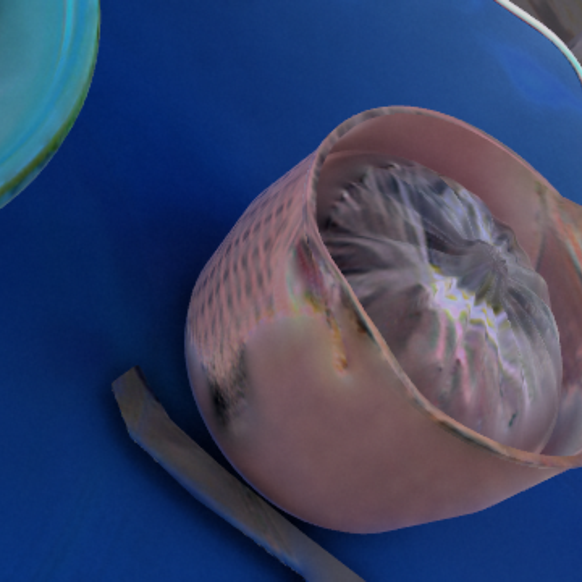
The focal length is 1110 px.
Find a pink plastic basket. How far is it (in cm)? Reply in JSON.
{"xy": [340, 382], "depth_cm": 40.3}
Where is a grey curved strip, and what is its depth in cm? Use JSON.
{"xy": [162, 430], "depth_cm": 45.4}
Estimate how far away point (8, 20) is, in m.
0.45
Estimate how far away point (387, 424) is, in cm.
40.2
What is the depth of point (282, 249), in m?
0.42
